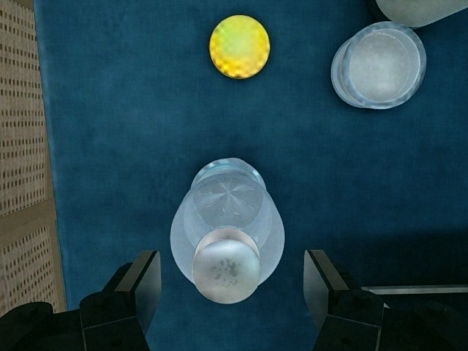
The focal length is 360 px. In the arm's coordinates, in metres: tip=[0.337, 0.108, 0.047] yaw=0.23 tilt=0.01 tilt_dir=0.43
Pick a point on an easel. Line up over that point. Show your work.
Easel: pixel (416, 287)
Spot straight below the gripper: (232, 270)
Error right in the picture ≈ 0.167 m
Error up in the picture ≈ -0.093 m
Picture right, in the arm's axes = (cos(yaw), sin(yaw)) = (cos(0.23), sin(0.23)) = (0.974, 0.228)
Picture up, in the arm's axes = (-sin(yaw), cos(yaw)) = (-0.228, 0.974)
Move = error right × picture right + error up × picture up = 0.167 × (0.974, 0.228) + (-0.093) × (-0.228, 0.974) = (0.184, -0.053) m
New position = tip + move = (0.337, 0.108) + (0.184, -0.053) = (0.521, 0.055) m
Distance to move = √(0.184² + (-0.053)²) = 0.191 m
Lined up already (within 0.02 m)? 0.191 ≥ 0.02, so no
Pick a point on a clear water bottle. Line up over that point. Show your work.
Clear water bottle: pixel (244, 189)
Spot straight below the gripper: (232, 270)
Error right in the picture ≈ 0.006 m
Error up in the picture ≈ 0.027 m
Picture right, in the arm's axes = (cos(yaw), sin(yaw)) = (cos(0.23), sin(0.23)) = (0.974, 0.228)
Picture up, in the arm's axes = (-sin(yaw), cos(yaw)) = (-0.228, 0.974)
Move = error right × picture right + error up × picture up = 0.006 × (0.974, 0.228) + 0.027 × (-0.228, 0.974) = (0.000, 0.028) m
New position = tip + move = (0.337, 0.108) + (0.000, 0.028) = (0.337, 0.136) m
Distance to move = √(0.000² + 0.028²) = 0.028 m
Lined up already (within 0.02 m)? 0.028 ≥ 0.02, so no
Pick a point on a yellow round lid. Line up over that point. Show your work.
Yellow round lid: pixel (249, 39)
Spot straight below the gripper: (232, 270)
Error right in the picture ≈ 0.015 m
Error up in the picture ≈ 0.123 m
Picture right, in the arm's axes = (cos(yaw), sin(yaw)) = (cos(0.23), sin(0.23)) = (0.974, 0.228)
Picture up, in the arm's axes = (-sin(yaw), cos(yaw)) = (-0.228, 0.974)
Move = error right × picture right + error up × picture up = 0.015 × (0.974, 0.228) + 0.123 × (-0.228, 0.974) = (-0.013, 0.123) m
New position = tip + move = (0.337, 0.108) + (-0.013, 0.123) = (0.324, 0.231) m
Distance to move = √((-0.013)² + 0.123²) = 0.124 m
Lined up already (within 0.02 m)? 0.124 ≥ 0.02, so no
